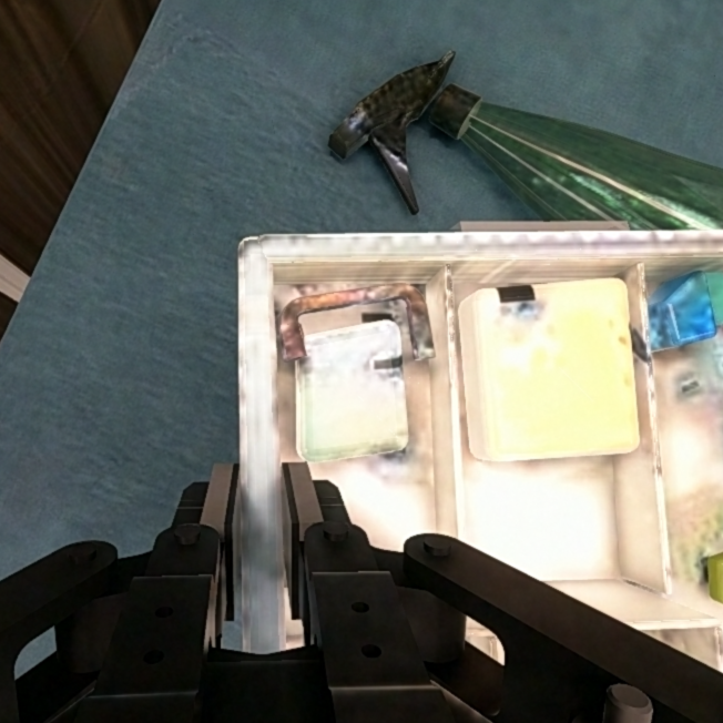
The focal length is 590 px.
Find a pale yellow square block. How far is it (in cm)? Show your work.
Position in the image: (573, 359)
Edge pixels: (541, 283), (555, 457)
Size in pixels = sqrt((555 - 541)^2 + (457 - 283)^2) = 175 px
Physical size ≈ 5.2 cm
Distance from the camera = focal length * physical size / size in pixels = 590 * 5.2 / 175 = 17.5 cm
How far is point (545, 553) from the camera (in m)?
0.188
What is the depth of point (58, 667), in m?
0.106
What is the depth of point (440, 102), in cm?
39.5
